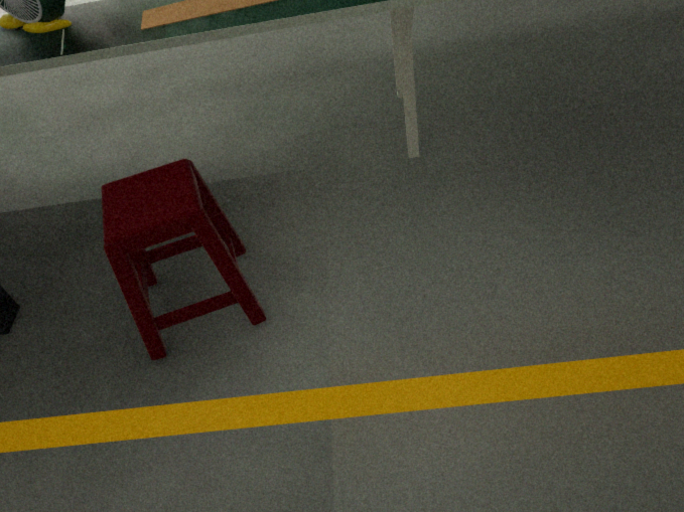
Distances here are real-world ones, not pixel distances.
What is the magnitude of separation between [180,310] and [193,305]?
1.57 inches

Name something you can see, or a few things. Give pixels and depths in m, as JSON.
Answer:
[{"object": "red stool", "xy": [154, 221], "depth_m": 1.471}, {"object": "desk fan", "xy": [35, 1], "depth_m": 1.579}]

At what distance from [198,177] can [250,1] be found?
50.6 centimetres

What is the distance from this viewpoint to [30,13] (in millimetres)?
1628

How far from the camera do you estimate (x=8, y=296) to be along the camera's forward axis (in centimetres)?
192.5

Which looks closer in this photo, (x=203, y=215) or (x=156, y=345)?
(x=203, y=215)

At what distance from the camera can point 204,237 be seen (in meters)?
1.526

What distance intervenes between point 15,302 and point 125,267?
0.725m

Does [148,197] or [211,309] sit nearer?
[148,197]

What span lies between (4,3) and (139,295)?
934mm

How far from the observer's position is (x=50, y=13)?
5.243 feet

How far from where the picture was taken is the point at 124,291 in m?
1.549

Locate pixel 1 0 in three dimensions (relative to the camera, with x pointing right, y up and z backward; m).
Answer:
(-0.988, 0.734, -1.632)

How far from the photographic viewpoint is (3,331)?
189.0 cm

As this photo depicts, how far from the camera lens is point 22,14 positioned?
1.640 meters

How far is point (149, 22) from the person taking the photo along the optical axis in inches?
61.39

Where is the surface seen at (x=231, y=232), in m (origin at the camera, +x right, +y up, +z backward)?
(-0.378, 0.076, -1.887)

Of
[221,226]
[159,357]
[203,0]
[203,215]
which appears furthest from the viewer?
[221,226]
